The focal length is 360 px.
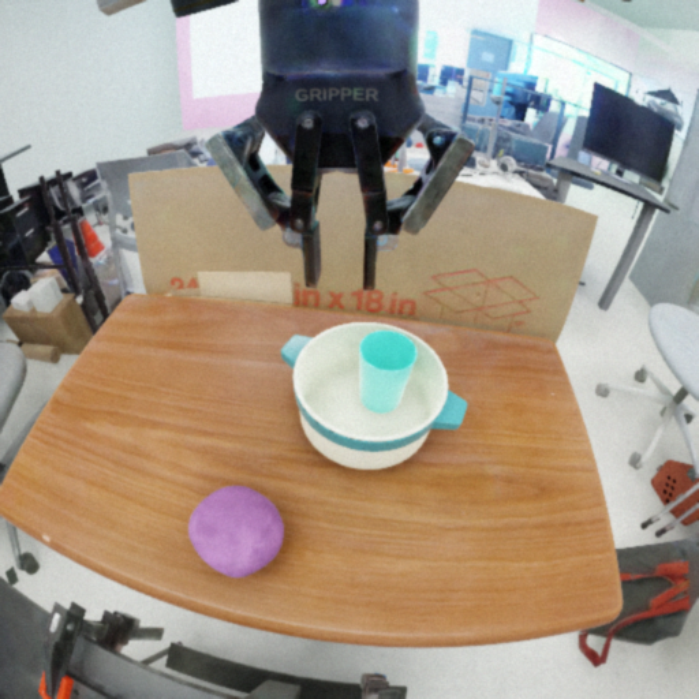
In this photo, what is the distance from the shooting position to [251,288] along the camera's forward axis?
0.450 metres

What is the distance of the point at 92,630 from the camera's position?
191 mm

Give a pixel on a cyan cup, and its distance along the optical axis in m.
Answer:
(387, 367), 0.336 m

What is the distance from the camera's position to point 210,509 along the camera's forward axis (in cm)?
20.0

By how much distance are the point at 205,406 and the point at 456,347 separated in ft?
0.911

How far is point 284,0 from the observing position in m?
0.092

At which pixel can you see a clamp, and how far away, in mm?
(59, 628), 150 mm

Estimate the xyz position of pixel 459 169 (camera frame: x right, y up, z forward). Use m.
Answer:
(0.053, 0.087, 0.153)

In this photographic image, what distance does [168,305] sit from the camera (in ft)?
1.404

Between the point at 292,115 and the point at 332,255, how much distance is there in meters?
0.273

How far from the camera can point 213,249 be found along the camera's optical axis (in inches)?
16.49

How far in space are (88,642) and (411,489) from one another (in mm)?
327

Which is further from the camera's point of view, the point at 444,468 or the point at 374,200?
the point at 444,468

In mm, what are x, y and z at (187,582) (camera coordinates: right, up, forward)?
(-118, -170, 206)

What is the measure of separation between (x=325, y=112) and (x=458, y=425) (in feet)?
0.740

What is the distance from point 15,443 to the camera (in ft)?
2.853

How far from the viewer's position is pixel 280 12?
9.7cm

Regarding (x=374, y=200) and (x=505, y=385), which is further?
(x=505, y=385)
